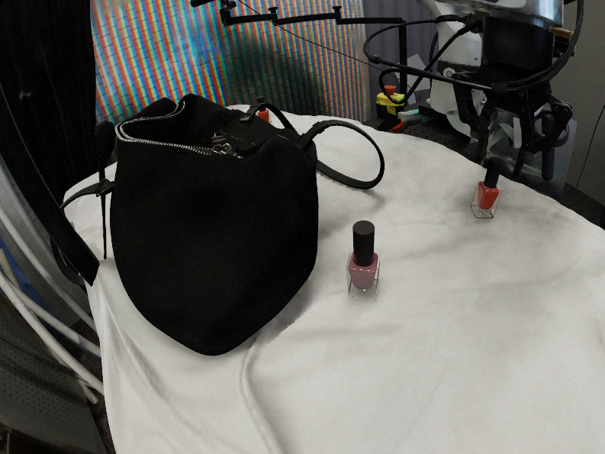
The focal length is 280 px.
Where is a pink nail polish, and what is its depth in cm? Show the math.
Pixel: (358, 281)
Edges: (346, 273), (379, 275)
Size in the image = √((379 − 346)² + (275 − 273)²) = 33 px
Actual size ≈ 2.8 cm
Distance = focal length × actual size / size in the image = 280 × 2.8 / 33 = 23.8 cm
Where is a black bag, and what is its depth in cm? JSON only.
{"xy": [257, 205], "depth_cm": 18.6}
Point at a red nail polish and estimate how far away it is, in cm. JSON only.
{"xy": [484, 199], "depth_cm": 29.5}
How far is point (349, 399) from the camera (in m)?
0.194
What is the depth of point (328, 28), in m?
1.204
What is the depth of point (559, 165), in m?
0.543
